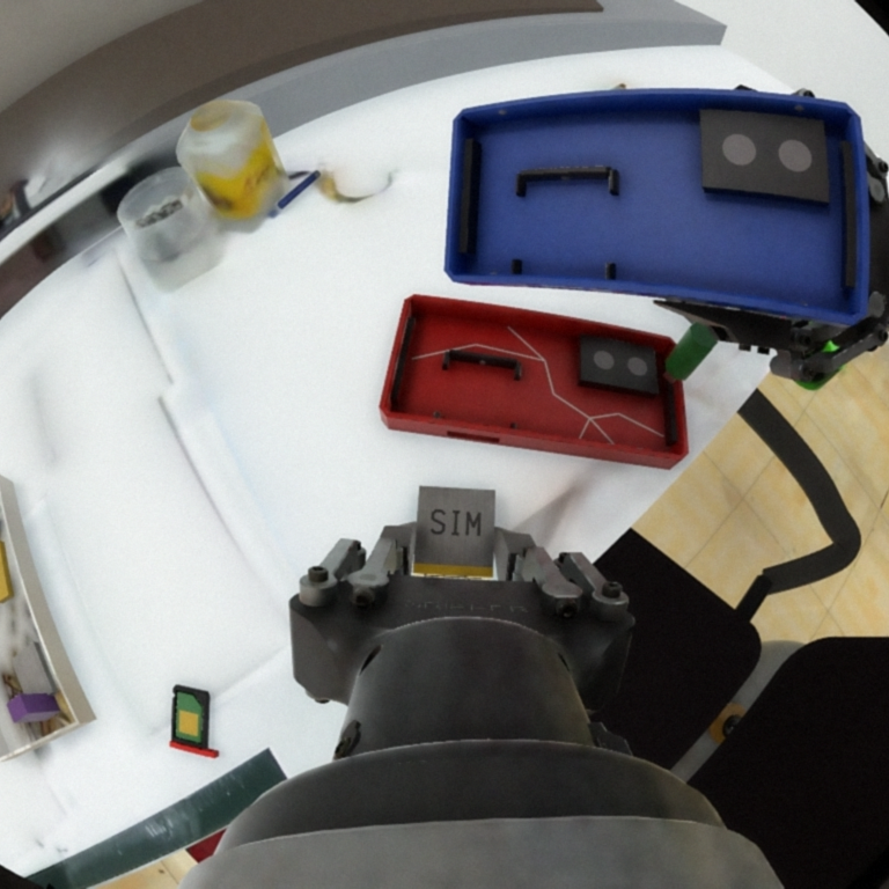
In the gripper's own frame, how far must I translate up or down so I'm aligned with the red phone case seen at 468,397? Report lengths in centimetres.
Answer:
6 up
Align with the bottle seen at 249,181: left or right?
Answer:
left
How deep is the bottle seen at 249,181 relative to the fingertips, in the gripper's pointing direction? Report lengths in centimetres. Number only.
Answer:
8
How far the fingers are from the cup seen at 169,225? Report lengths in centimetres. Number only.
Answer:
30
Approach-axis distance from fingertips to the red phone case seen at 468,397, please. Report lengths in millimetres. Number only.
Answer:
39
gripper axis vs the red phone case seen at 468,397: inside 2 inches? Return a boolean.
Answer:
False
